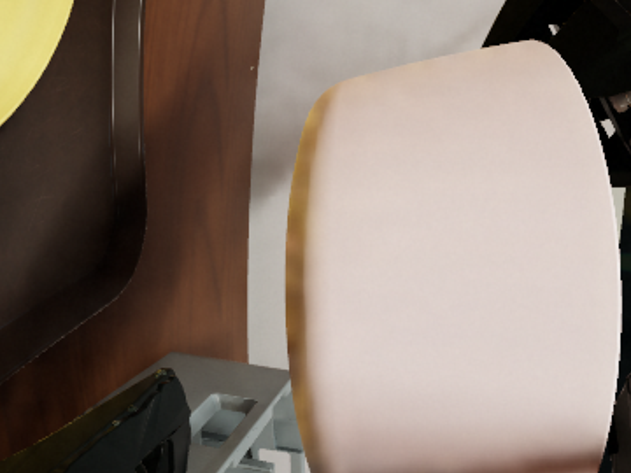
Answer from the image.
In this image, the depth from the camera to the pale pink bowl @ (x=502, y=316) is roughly 6.6 centimeters.
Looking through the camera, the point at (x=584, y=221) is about 6.4 centimeters away.
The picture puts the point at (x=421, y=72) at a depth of 9.2 centimeters.
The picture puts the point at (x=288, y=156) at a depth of 51.3 centimeters.
